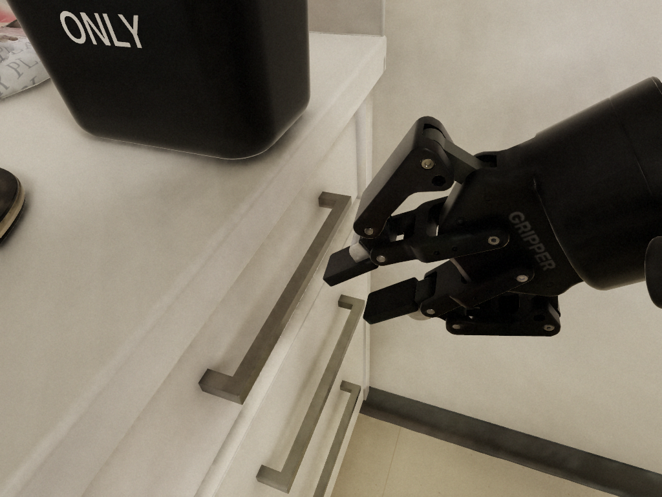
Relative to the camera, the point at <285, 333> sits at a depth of 43.1 centimeters.
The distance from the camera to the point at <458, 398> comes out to 88.1 centimeters.
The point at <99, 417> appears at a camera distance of 17.6 centimeters.
